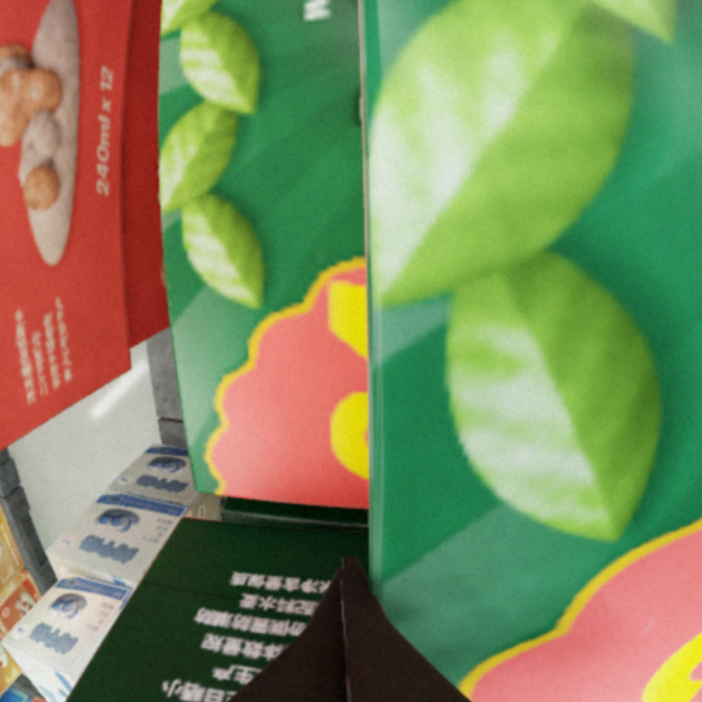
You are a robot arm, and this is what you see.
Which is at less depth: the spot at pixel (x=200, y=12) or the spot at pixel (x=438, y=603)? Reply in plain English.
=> The spot at pixel (x=200, y=12) and the spot at pixel (x=438, y=603) differ in depth, and the closer of them is the spot at pixel (x=438, y=603).
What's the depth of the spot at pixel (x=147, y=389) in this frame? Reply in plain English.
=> The distance from the camera to the spot at pixel (x=147, y=389) comes out to 1544 millimetres.
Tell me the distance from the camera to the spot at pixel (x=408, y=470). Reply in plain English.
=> In camera coordinates, the spot at pixel (x=408, y=470) has a depth of 71 millimetres.
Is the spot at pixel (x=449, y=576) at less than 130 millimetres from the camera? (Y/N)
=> Y
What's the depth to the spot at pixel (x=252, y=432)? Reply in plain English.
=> The z-distance from the camera to the spot at pixel (x=252, y=432) is 221 millimetres.
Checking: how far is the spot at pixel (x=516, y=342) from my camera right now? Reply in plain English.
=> The depth at the spot at pixel (x=516, y=342) is 63 millimetres.
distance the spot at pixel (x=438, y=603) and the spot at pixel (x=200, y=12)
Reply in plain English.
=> Straight-line distance, the spot at pixel (x=438, y=603) to the spot at pixel (x=200, y=12): 224 millimetres.
